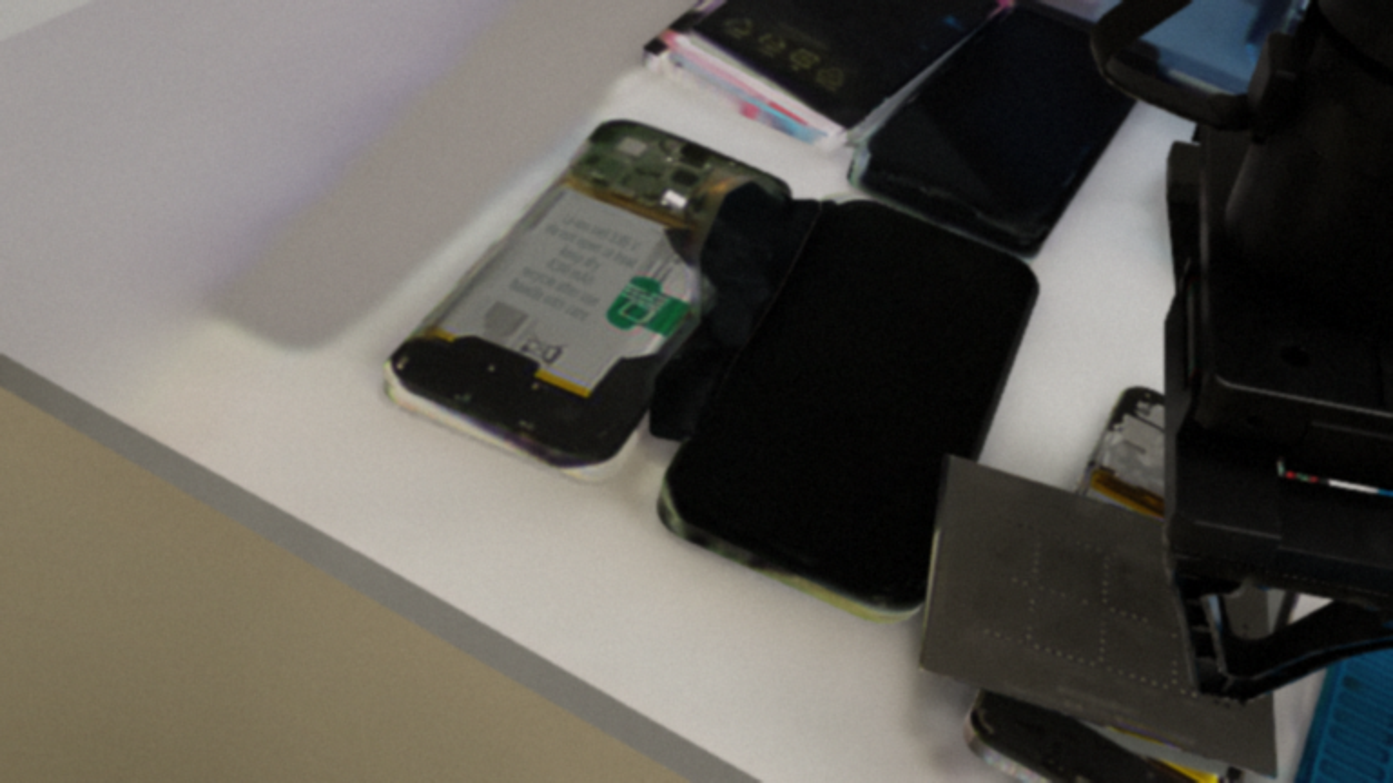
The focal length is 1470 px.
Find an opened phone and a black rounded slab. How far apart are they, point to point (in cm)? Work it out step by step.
Opened phone: at (583, 251), depth ~ 48.4 cm
Black rounded slab: at (889, 392), depth ~ 45.3 cm
Gap across the image ~ 10.8 cm
Depth gap = 48.4 - 45.3 = 3.1 cm
Total distance = sqrt(gap across the image**2 + depth gap**2) = sqrt(10.8**2 + 3.1**2) = 11.2 cm
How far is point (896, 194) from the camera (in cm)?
53.5
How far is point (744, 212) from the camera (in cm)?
49.6
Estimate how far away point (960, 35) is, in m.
0.596
